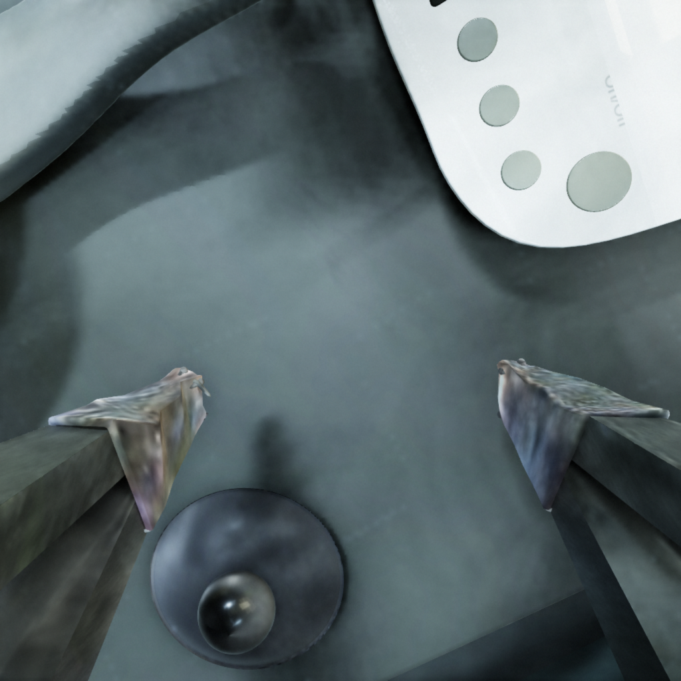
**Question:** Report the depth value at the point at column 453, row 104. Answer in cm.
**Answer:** 9.9 cm

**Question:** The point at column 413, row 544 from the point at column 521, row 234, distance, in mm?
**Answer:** 97 mm

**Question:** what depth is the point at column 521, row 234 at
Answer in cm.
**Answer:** 10.1 cm

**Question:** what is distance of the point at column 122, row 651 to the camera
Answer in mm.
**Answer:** 141 mm

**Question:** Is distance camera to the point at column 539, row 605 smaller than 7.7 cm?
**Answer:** no

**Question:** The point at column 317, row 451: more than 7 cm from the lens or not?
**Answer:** yes

